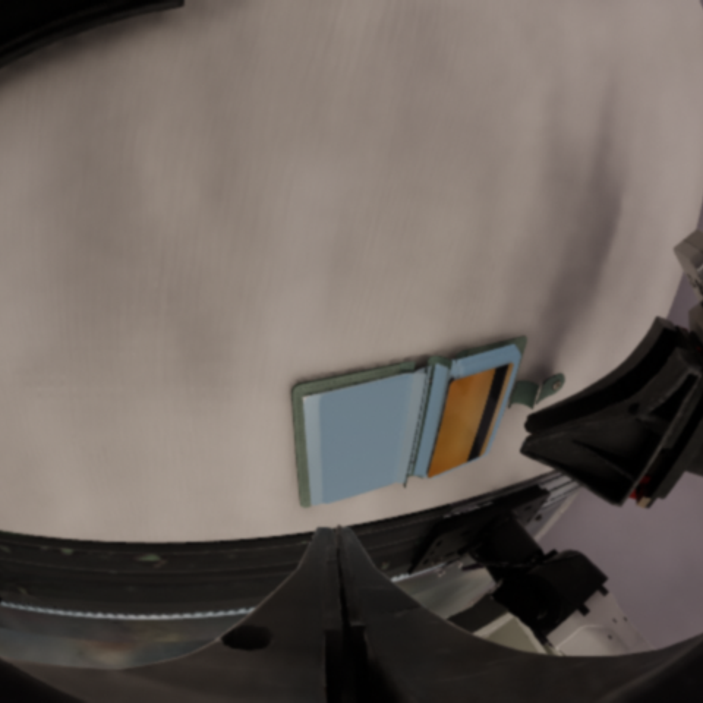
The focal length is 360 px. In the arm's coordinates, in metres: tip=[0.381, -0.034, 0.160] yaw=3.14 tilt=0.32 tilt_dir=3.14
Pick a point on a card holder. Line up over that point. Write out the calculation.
Card holder: at (374, 441)
Going straight down, the gripper lands at: (273, 385)
Gap right in the image ≈ 0.055 m
Gap up in the image ≈ -0.050 m
Image right, in the arm's axes = (cos(yaw), sin(yaw)) = (cos(3.14), sin(3.14)) = (-1.000, 0.002)
Image up, in the arm's axes = (-sin(yaw), cos(yaw)) = (-0.002, -1.000)
Move = gap right · image right + gap up · image up = 0.055 · (-1.000, 0.002) + (-0.050) · (-0.002, -1.000) = (-0.055, 0.050) m
New position = tip + move = (0.381, -0.034) + (-0.055, 0.050) = (0.326, 0.016) m
Distance to move = √((-0.055)² + 0.050²) = 0.074 m
Lined up before moving (within 0.02 m)? 0.074 ≥ 0.02, so no
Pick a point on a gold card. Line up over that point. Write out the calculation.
Gold card: at (479, 410)
Going straight down, the gripper lands at: (273, 385)
Gap right in the image ≈ 0.128 m
Gap up in the image ≈ -0.041 m
Image right, in the arm's axes = (cos(yaw), sin(yaw)) = (cos(3.14), sin(3.14)) = (-1.000, 0.002)
Image up, in the arm's axes = (-sin(yaw), cos(yaw)) = (-0.002, -1.000)
Move = gap right · image right + gap up · image up = 0.128 · (-1.000, 0.002) + (-0.041) · (-0.002, -1.000) = (-0.128, 0.041) m
New position = tip + move = (0.381, -0.034) + (-0.128, 0.041) = (0.253, 0.007) m
Distance to move = √((-0.128)² + 0.041²) = 0.134 m
Lined up before moving (within 0.02 m)? 0.134 ≥ 0.02, so no
